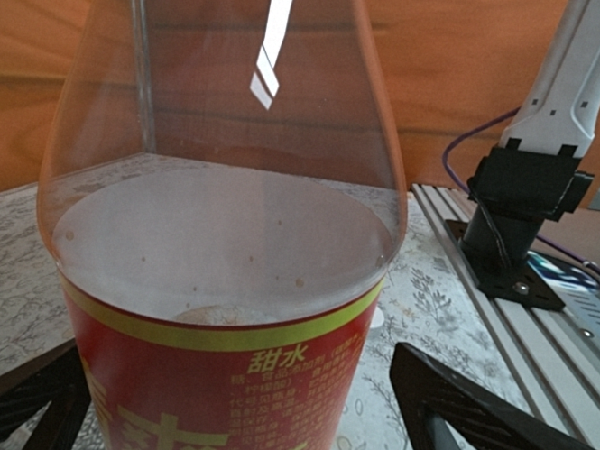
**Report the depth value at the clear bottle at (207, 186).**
Approximately 28 mm

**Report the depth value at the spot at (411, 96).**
Approximately 653 mm

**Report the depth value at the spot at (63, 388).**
Approximately 59 mm

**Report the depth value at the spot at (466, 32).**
Approximately 599 mm

